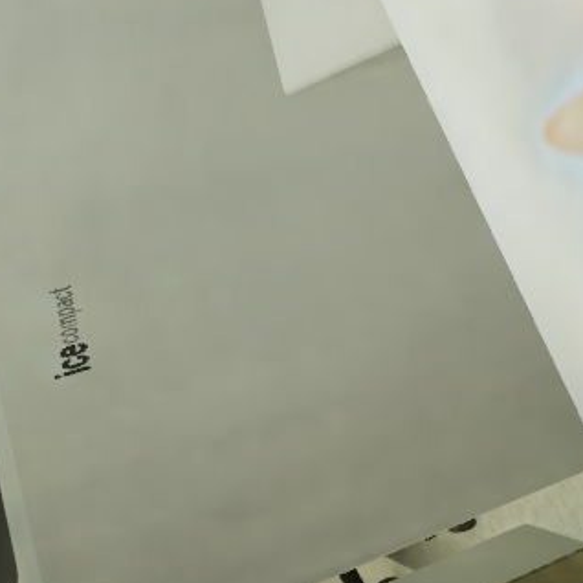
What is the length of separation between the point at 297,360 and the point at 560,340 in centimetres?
29.7

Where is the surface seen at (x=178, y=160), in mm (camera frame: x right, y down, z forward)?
(-41, -48, 414)

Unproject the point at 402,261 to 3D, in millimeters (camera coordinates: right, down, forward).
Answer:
(51, -14, 495)

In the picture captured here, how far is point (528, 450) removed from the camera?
2.108ft

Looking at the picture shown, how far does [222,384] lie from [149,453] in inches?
1.80

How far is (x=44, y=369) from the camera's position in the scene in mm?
440

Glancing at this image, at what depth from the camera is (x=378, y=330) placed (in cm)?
51.5

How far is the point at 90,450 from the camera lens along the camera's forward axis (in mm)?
476

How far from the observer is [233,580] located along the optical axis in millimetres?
584

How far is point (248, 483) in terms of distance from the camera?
1.766 ft

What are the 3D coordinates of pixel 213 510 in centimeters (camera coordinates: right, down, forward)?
(-3.8, 10.8, 53.9)

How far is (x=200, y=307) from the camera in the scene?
458 millimetres

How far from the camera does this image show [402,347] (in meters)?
0.53

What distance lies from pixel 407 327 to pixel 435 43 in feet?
1.02

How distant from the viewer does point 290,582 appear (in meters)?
0.61
